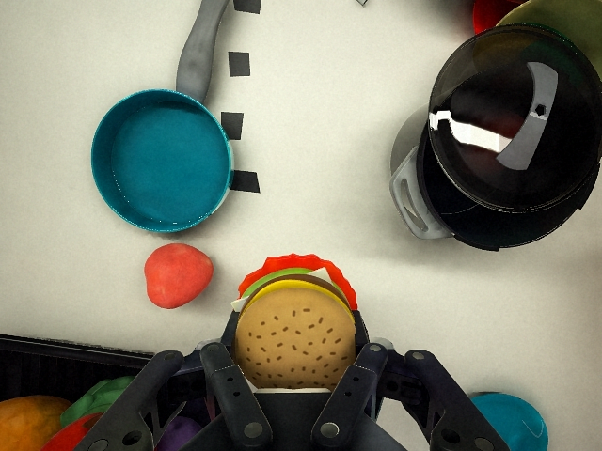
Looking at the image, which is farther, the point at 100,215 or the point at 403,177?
the point at 100,215

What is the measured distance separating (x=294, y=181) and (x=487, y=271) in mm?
191

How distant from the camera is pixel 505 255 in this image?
306 mm

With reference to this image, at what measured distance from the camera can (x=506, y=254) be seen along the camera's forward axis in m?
0.306

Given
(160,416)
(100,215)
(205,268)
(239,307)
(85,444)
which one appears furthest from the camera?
(100,215)

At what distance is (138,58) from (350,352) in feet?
0.951

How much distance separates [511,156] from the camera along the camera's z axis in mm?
197

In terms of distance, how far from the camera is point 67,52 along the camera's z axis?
0.294m

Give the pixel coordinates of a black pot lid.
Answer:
(505,130)

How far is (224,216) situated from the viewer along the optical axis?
30.8cm

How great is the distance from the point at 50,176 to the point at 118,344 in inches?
6.56

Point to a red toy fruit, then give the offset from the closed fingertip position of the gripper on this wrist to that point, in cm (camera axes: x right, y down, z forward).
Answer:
[173, 278], offset (-9.5, -1.8, 5.1)

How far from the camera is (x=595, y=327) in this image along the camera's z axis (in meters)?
0.312

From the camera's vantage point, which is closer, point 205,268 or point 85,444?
point 85,444

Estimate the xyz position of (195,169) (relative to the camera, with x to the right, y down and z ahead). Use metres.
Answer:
(-0.093, -0.049, 0.300)

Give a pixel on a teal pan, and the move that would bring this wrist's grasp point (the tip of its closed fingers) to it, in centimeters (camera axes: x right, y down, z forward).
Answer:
(184, 170), offset (-9.9, -10.7, 8.7)

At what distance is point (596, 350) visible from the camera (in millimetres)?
315

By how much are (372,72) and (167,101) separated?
0.175 metres

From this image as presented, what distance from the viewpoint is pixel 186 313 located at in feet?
1.051

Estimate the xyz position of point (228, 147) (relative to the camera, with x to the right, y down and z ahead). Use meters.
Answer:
(-0.058, -0.062, 0.274)
